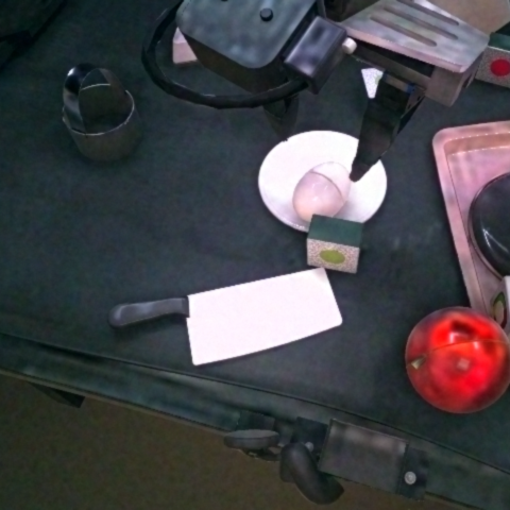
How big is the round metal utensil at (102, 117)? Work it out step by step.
Real size ≈ 7.5 cm
Edge pixels: (74, 67), (124, 157)
Apparent size = √((124 - 74)² + (157 - 67)²) = 103 px
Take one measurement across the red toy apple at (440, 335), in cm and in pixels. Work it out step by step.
Real size ≈ 5.4 cm
Edge pixels: (407, 344), (496, 322)
Apparent size = √((496 - 407)² + (344 - 322)²) = 92 px
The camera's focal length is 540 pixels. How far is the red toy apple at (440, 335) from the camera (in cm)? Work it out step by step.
Depth = focal length · real size / apparent size = 540 · 5.4 / 92 = 31.7 cm
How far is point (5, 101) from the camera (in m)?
0.468
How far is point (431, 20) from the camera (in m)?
0.281
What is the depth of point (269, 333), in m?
0.364
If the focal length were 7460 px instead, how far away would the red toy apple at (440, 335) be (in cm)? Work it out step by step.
Depth = focal length · real size / apparent size = 7460 · 5.4 / 92 = 437.9 cm
